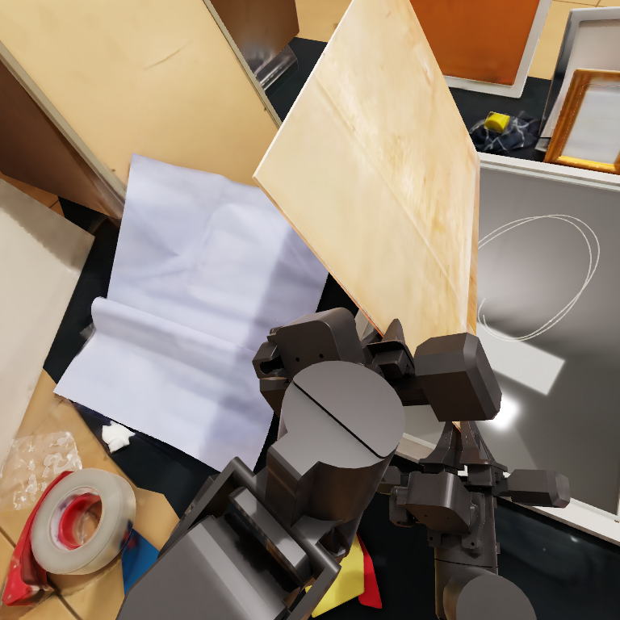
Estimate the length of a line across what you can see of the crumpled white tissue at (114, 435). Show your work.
Physical size ≈ 3.8 cm
Opposite edges: (105, 441), (126, 428)
Size in the image = √((126 - 105)² + (441 - 428)²) = 25 px
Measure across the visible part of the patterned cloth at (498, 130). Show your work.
Physical size ≈ 7.6 cm
Opposite edges: (496, 113), (502, 150)
Size in the image = √((502 - 496)² + (150 - 113)²) = 37 px
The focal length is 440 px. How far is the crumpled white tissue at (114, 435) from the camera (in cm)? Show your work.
Depth = focal length × physical size / size in the image = 440 × 3.8 / 25 = 66.9 cm
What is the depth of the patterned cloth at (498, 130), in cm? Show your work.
Depth = focal length × physical size / size in the image = 440 × 7.6 / 37 = 90.4 cm
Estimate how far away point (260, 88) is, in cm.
90.0
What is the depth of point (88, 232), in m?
0.950
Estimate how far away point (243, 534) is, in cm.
23.2
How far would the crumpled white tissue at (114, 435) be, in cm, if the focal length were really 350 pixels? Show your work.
Depth = focal length × physical size / size in the image = 350 × 3.8 / 25 = 53.2 cm
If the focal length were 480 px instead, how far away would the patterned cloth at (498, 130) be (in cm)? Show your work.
Depth = focal length × physical size / size in the image = 480 × 7.6 / 37 = 98.6 cm
